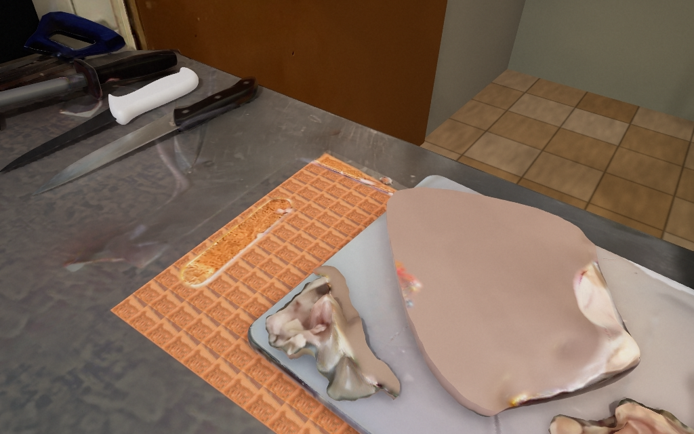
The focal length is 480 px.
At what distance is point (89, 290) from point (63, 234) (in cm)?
8.6

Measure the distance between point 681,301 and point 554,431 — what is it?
7.58 inches

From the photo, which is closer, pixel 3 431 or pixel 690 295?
pixel 3 431

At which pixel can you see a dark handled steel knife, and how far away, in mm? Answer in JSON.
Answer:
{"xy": [98, 159], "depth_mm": 550}

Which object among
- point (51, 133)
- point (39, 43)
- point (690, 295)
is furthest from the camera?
point (39, 43)

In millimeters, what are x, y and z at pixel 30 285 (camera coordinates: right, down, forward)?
(-271, 58, 410)

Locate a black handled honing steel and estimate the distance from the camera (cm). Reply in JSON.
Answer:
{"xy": [89, 81], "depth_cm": 65.5}

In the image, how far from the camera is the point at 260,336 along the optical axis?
36.7cm

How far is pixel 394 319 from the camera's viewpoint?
385 millimetres

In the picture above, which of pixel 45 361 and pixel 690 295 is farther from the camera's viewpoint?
pixel 690 295

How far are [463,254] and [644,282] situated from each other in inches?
6.59

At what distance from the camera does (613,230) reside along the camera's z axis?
0.499 meters

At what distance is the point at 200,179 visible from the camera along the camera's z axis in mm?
537

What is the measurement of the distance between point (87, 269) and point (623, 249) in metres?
0.510

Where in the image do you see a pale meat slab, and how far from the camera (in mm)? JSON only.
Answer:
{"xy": [555, 327], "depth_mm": 355}

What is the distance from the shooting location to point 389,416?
0.322 meters

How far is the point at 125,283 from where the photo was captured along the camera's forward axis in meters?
0.417

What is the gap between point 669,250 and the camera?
1.574 ft

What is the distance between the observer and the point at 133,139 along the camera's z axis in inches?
22.86

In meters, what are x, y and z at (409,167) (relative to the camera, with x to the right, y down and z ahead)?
(0.074, -0.060, 0.574)

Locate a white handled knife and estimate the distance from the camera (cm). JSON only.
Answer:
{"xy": [181, 84], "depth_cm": 67.7}
